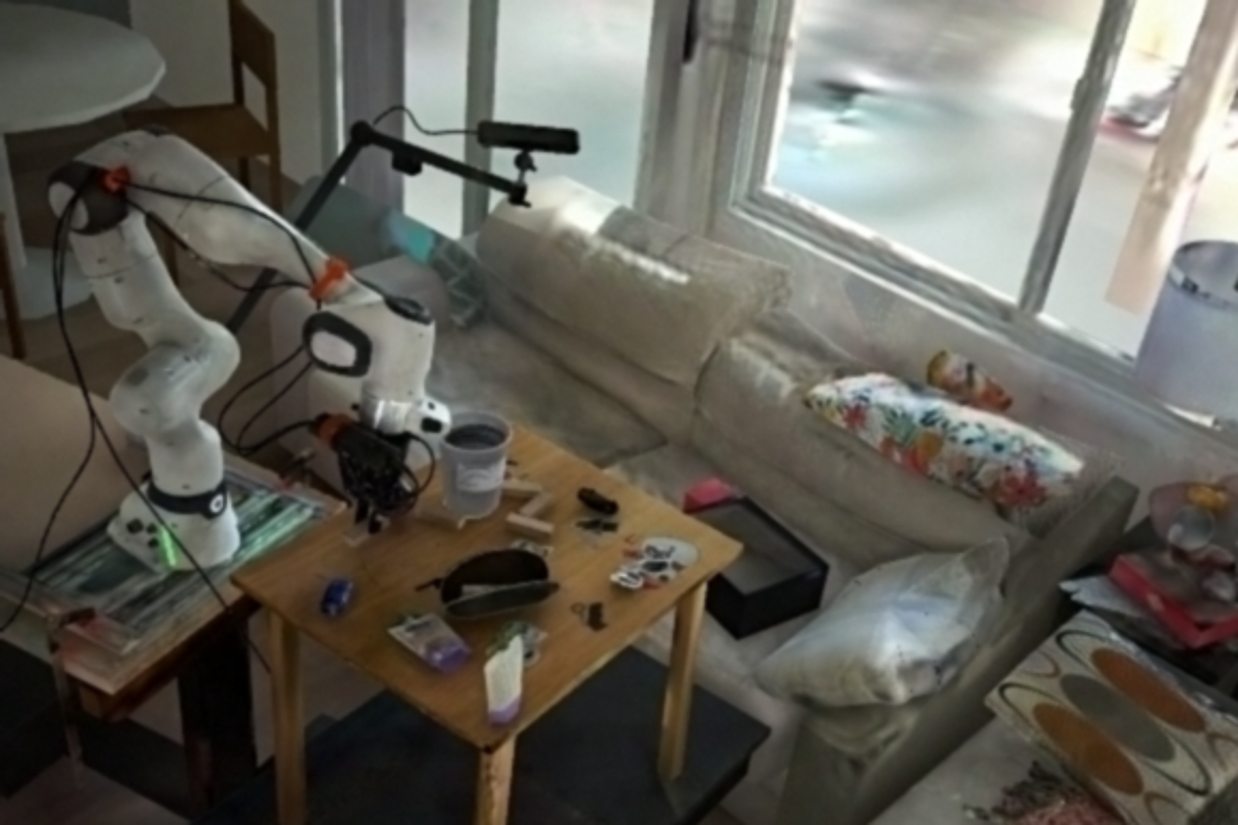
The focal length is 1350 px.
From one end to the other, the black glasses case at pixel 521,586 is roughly 16 centimetres.
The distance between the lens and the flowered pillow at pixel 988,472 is 290 centimetres.
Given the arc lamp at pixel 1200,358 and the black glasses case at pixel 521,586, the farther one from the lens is the arc lamp.
